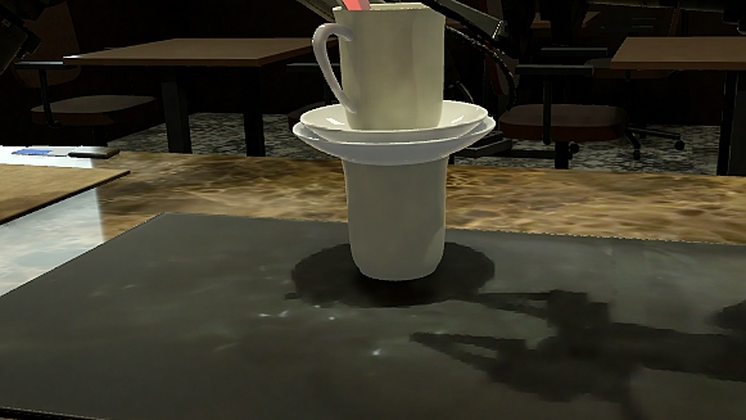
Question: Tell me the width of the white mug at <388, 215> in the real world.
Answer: 78 mm

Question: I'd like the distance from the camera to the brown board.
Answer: 1024 mm

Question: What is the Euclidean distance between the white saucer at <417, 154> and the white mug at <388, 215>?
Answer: 62 mm

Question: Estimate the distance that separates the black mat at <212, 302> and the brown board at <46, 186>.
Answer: 477 mm

